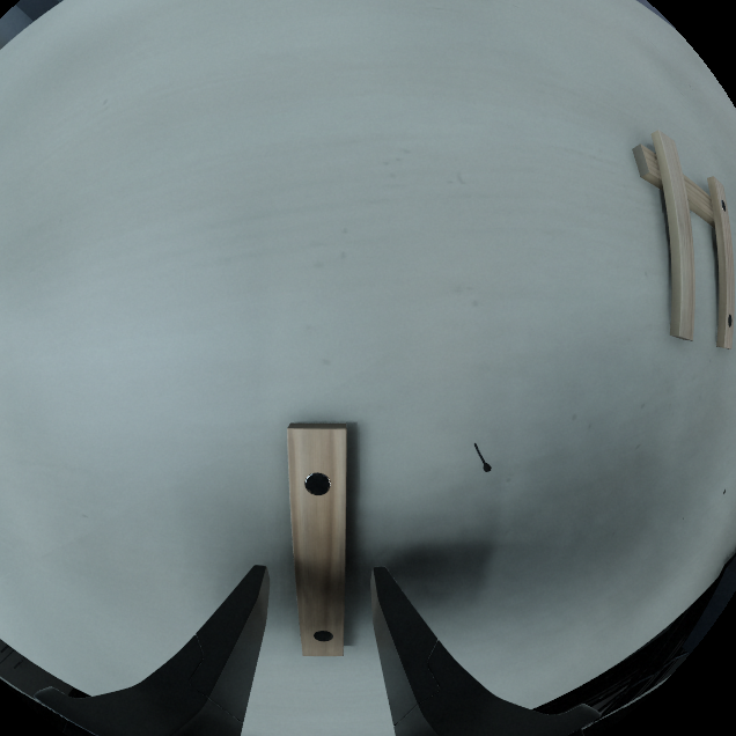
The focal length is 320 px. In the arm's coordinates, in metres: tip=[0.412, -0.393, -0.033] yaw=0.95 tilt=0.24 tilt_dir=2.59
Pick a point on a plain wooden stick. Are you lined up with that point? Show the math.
Plain wooden stick: at (681, 287)
Spot straight below the gripper: (320, 566)
Gap right in the picture ≈ 0.169 m
Gap up in the picture ≈ 0.102 m
Picture right, in the arm's axes = (cos(yaw), sin(yaw)) = (cos(0.95), sin(0.95)) = (0.582, 0.813)
Picture up, in the arm's axes = (-sin(yaw), cos(yaw)) = (-0.813, 0.582)
Move = gap right × picture right + gap up × picture up = 0.169 × (0.582, 0.813) + 0.102 × (-0.813, 0.582) = (0.015, 0.197) m
Target = tip + move = (0.412, -0.393) + (0.015, 0.197) = (0.427, -0.196) m
Length of the move = √(0.015² + 0.197²) = 0.198 m
Lined up (within 0.02 m)? 0.198 ≥ 0.02, so no
